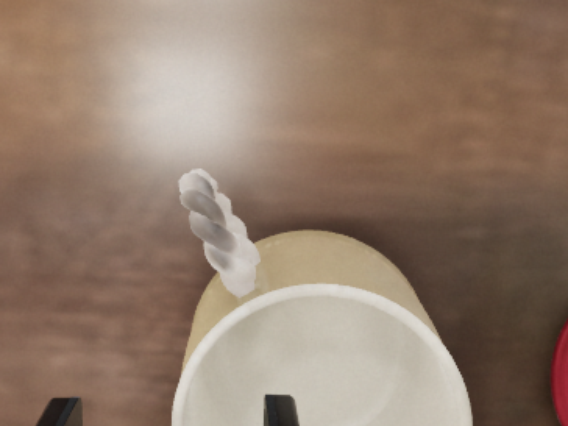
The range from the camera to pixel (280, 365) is 10.0 inches.
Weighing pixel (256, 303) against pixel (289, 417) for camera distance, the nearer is pixel (289, 417).
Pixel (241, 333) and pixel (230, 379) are 0.7 inches apart.
